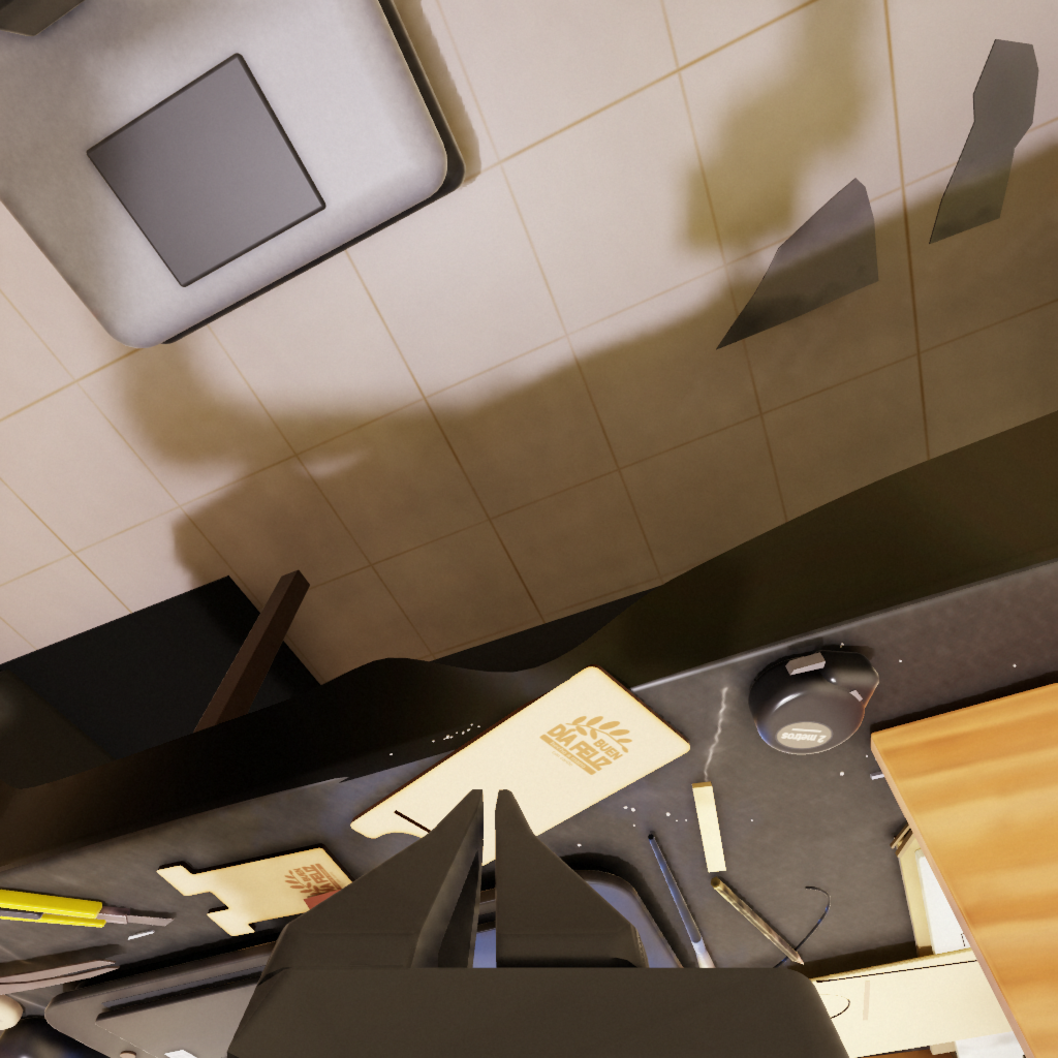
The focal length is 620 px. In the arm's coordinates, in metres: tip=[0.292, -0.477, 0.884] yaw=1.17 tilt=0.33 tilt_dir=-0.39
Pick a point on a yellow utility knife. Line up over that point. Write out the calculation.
Yellow utility knife: at (73, 910)
Spot straight below the gripper: (518, 263)
Error right in the image ≈ -0.285 m
Error up in the image ≈ -0.278 m
Image right, in the arm's axes = (cos(yaw), sin(yaw)) = (cos(1.17), sin(1.17)) = (0.390, 0.921)
Image up, in the arm's axes = (-sin(yaw), cos(yaw)) = (-0.921, 0.390)
Move = error right × image right + error up × image up = -0.285 × (0.390, 0.921) + (-0.278) × (-0.921, 0.390) = (0.145, -0.371) m
Target = tip + move = (0.292, -0.477) + (0.145, -0.371) = (0.437, -0.848) m
Distance to move = √(0.145² + (-0.371)²) = 0.398 m
Already lined up (within 0.02 m)? 0.398 ≥ 0.02, so no
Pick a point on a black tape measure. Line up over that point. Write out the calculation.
Black tape measure: at (817, 713)
Spot straight below the gripper: (518, 263)
Error right in the image ≈ 0.145 m
Error up in the image ≈ -0.082 m
Image right, in the arm's axes = (cos(yaw), sin(yaw)) = (cos(1.17), sin(1.17)) = (0.390, 0.921)
Image up, in the arm's axes = (-sin(yaw), cos(yaw)) = (-0.921, 0.390)
Move = error right × image right + error up × image up = 0.145 × (0.390, 0.921) + (-0.082) × (-0.921, 0.390) = (0.132, 0.102) m
Target = tip + move = (0.292, -0.477) + (0.132, 0.102) = (0.424, -0.375) m
Distance to move = √(0.132² + 0.102²) = 0.167 m
Already lined up (within 0.02 m)? 0.167 ≥ 0.02, so no
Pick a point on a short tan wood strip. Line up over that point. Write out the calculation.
Short tan wood strip: at (714, 842)
Spot straight below the gripper: (518, 263)
Error right in the image ≈ 0.123 m
Error up in the image ≈ -0.215 m
Image right, in the arm's axes = (cos(yaw), sin(yaw)) = (cos(1.17), sin(1.17)) = (0.390, 0.921)
Image up, in the arm's axes = (-sin(yaw), cos(yaw)) = (-0.921, 0.390)
Move = error right × image right + error up × image up = 0.123 × (0.390, 0.921) + (-0.215) × (-0.921, 0.390) = (0.246, 0.029) m
Target = tip + move = (0.292, -0.477) + (0.246, 0.029) = (0.538, -0.448) m
Distance to move = √(0.246² + 0.029²) = 0.248 m
Already lined up (within 0.02 m)? 0.248 ≥ 0.02, so no
